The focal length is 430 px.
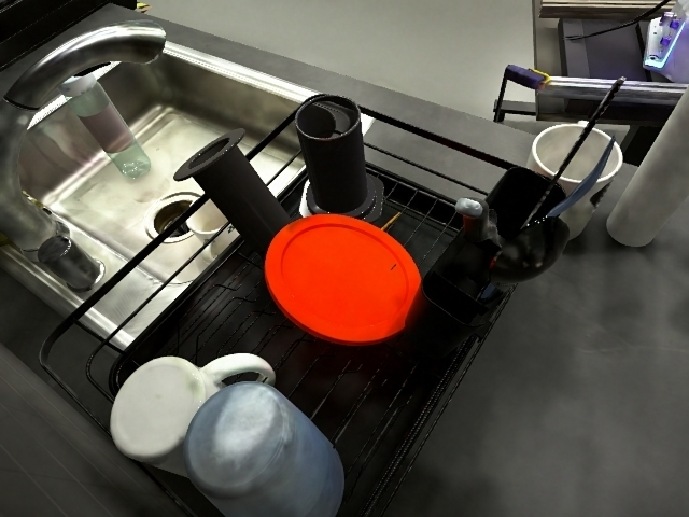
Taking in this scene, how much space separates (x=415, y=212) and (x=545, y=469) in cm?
28.7

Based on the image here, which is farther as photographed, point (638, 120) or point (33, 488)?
point (638, 120)

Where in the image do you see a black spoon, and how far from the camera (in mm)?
(545, 239), 233 mm

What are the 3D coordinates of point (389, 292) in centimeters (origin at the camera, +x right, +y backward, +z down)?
(4.4, -42.1, 3.3)

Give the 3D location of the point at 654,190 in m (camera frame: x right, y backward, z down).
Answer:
(0.308, -0.428, -0.068)

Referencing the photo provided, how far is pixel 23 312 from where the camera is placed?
53.6 cm

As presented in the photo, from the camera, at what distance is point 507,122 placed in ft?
6.098

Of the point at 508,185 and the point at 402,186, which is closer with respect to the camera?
the point at 508,185

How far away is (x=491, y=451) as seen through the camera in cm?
39.8

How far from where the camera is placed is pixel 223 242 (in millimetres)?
650

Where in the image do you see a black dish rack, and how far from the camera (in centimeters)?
[45, 365], 35.7 centimeters

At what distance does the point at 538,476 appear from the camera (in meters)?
0.383

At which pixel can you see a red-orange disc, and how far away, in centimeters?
(360, 305), 40.2 centimeters

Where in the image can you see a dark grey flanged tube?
(264, 217)

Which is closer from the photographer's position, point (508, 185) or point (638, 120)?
point (508, 185)

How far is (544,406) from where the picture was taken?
41.4 centimetres

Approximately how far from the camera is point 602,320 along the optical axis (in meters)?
0.454

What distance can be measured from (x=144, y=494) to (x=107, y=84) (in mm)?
762

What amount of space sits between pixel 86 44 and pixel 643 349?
0.673 meters

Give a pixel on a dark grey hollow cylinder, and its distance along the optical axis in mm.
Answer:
(331, 192), 451 mm

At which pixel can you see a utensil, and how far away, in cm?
[475, 209], 30.2 cm

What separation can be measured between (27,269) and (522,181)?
24.00 inches

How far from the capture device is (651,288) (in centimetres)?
46.8
